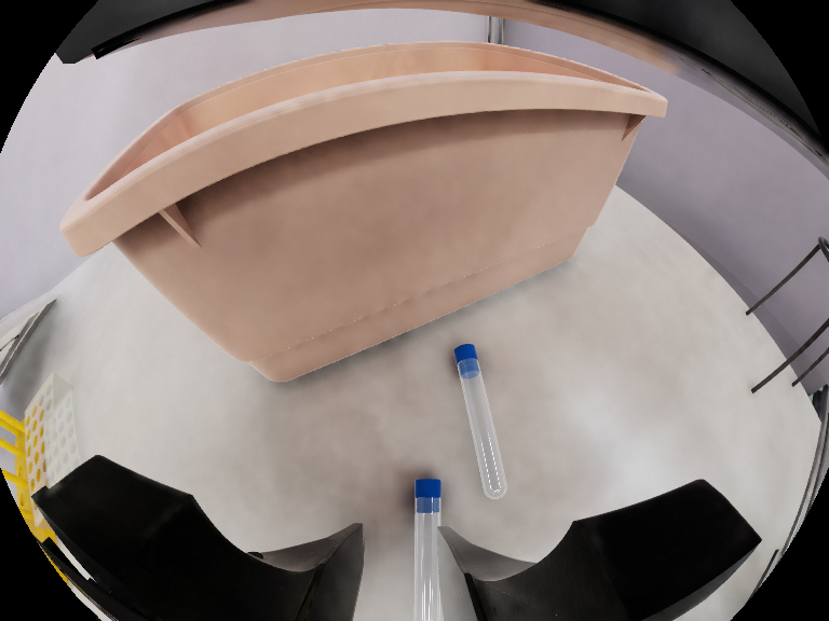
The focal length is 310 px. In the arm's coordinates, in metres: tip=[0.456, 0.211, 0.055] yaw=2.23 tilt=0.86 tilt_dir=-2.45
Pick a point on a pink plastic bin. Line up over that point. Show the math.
Pink plastic bin: pixel (502, 145)
Going straight down, the gripper lands at: (404, 521)
Error right in the image ≈ 0.043 m
Error up in the image ≈ 0.116 m
Image right, in the arm's axes = (cos(yaw), sin(yaw)) = (cos(2.23), sin(2.23)) = (-0.612, 0.790)
Image up, in the arm's axes = (-sin(yaw), cos(yaw)) = (-0.790, -0.612)
Move = error right · image right + error up · image up = 0.043 · (-0.612, 0.790) + 0.116 · (-0.790, -0.612) = (-0.118, -0.037) m
New position = tip + move = (0.456, 0.211) + (-0.118, -0.037) = (0.338, 0.174) m
Length of the move = √((-0.118)² + (-0.037)²) = 0.124 m
Lined up before the move (within 0.02 m)? 0.124 ≥ 0.02, so no
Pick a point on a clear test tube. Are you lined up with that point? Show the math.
Clear test tube: pixel (488, 439)
Going straight down, the gripper lands at: (404, 521)
Error right in the image ≈ 0.042 m
Error up in the image ≈ 0.040 m
Image right, in the arm's axes = (cos(yaw), sin(yaw)) = (cos(2.23), sin(2.23)) = (-0.612, 0.790)
Image up, in the arm's axes = (-sin(yaw), cos(yaw)) = (-0.790, -0.612)
Move = error right · image right + error up · image up = 0.042 · (-0.612, 0.790) + 0.040 · (-0.790, -0.612) = (-0.057, 0.009) m
New position = tip + move = (0.456, 0.211) + (-0.057, 0.009) = (0.399, 0.220) m
Length of the move = √((-0.057)² + 0.009²) = 0.058 m
Lined up (within 0.02 m)? 0.058 ≥ 0.02, so no
